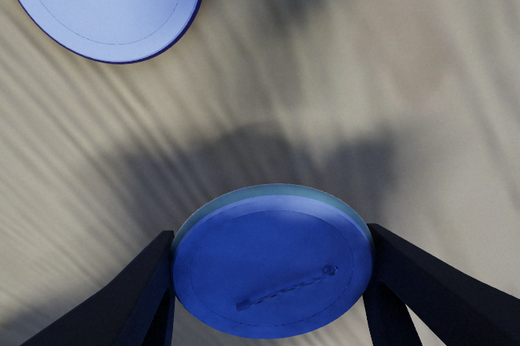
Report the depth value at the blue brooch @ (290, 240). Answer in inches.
Roughly 4 inches.
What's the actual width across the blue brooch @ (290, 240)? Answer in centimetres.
Roughly 5 centimetres.
